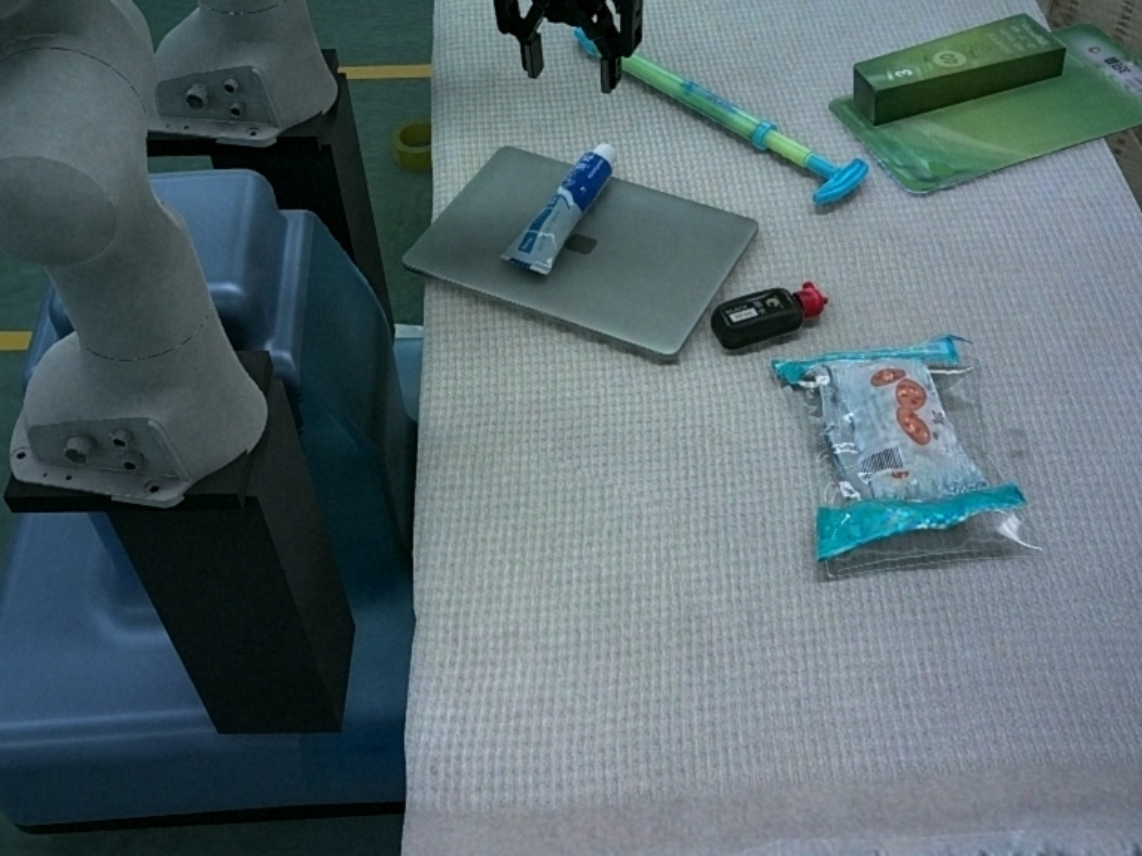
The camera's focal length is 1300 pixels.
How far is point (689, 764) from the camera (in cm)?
95.6
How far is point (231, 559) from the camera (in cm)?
121.2
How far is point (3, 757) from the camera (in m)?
1.485
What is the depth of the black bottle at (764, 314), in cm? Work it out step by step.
True span ≈ 8.8 cm
Edges: (712, 331), (801, 303)
Span in the image = √((801 - 712)² + (331 - 303)²) = 93 px
Distance from the camera = focal length · true span / span in the image = 1300 · 8.8 / 93 = 123.0 cm
